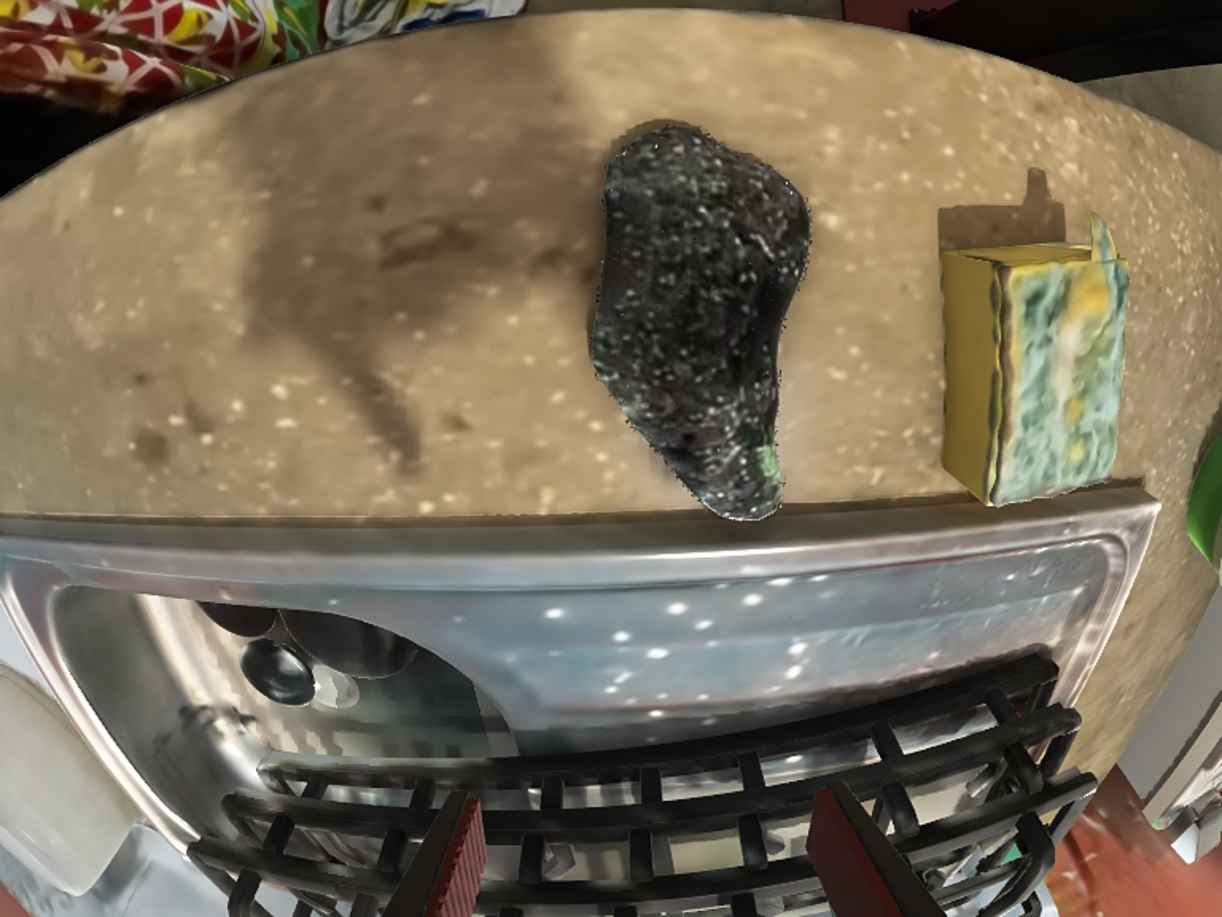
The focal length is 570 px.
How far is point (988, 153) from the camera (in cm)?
17.5
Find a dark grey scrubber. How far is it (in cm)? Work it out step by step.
Pixel: (696, 343)
Opposite edges: (597, 310), (782, 331)
Apparent size = sqrt((782 - 597)^2 + (331 - 310)^2) = 186 px
True size ≈ 6.4 cm
Distance from the camera = focal length * true size / apparent size = 570 * 6.4 / 186 = 19.6 cm
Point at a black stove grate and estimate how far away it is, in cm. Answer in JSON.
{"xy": [498, 769], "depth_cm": 26.7}
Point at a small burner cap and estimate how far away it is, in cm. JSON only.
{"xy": [277, 664], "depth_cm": 37.2}
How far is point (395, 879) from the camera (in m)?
0.204
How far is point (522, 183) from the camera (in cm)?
18.6
